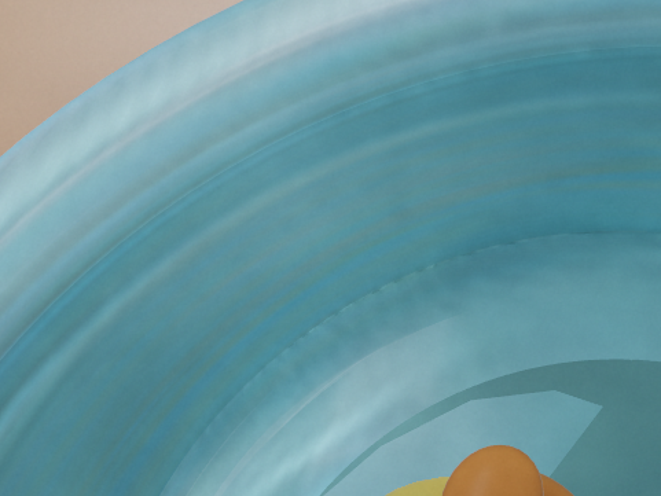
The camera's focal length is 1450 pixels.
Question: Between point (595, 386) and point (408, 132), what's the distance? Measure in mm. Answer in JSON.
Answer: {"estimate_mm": 80}

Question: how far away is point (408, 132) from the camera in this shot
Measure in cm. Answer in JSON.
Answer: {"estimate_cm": 19.0}

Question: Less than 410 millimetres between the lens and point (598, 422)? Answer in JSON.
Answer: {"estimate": true}

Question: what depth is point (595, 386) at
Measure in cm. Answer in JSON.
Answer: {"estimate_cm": 25.0}

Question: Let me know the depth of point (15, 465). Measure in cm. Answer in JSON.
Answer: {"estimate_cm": 20.0}

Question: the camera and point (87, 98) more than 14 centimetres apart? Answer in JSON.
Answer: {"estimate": true}

